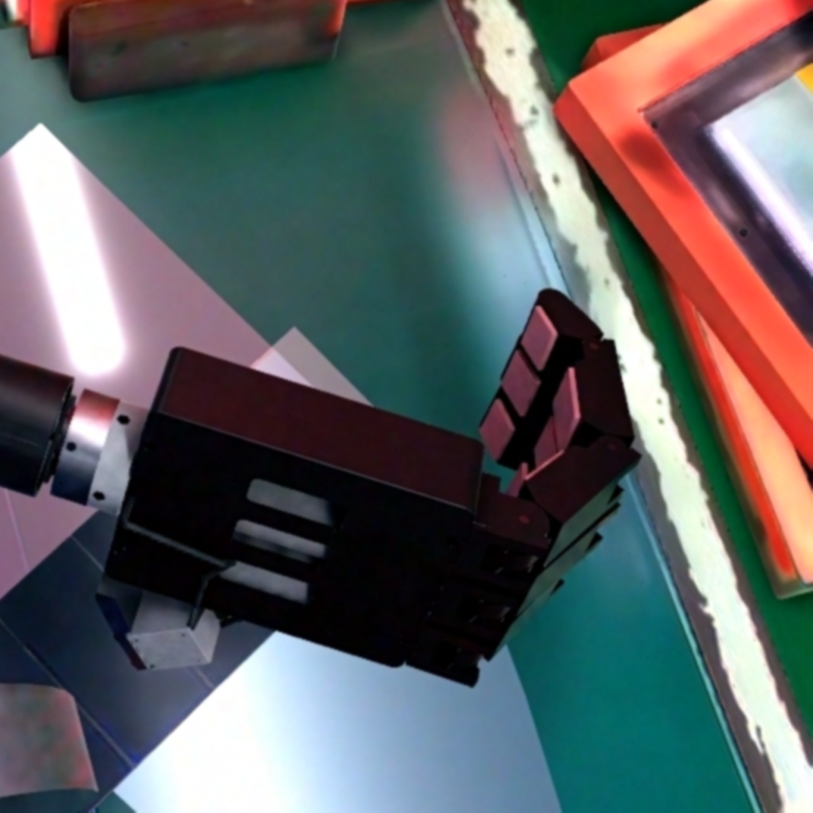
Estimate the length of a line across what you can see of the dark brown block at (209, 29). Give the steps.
Real size ≈ 15.4 cm
Edges: (69, 53), (345, 7)
Size in the image = √((345 - 69)² + (53 - 7)²) = 280 px
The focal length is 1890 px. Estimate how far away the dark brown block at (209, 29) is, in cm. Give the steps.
Distance = focal length · real size / size in the image = 1890 · 15.4 / 280 = 104.0 cm
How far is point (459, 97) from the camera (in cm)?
109.0
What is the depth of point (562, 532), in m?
0.738
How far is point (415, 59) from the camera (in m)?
1.095
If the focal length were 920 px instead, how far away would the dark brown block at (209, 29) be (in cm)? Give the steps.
Distance = focal length · real size / size in the image = 920 · 15.4 / 280 = 50.6 cm
